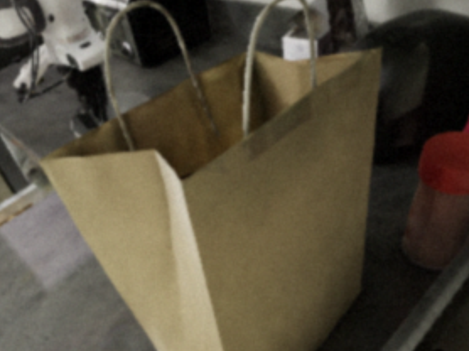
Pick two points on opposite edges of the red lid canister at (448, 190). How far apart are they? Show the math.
Actual size ≈ 18.1 cm
Opposite edges: (423, 268), (468, 133)
Size in the image = √((468 − 423)² + (268 − 133)²) = 142 px
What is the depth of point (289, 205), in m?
0.361
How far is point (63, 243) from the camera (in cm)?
73.2
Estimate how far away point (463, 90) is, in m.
0.671
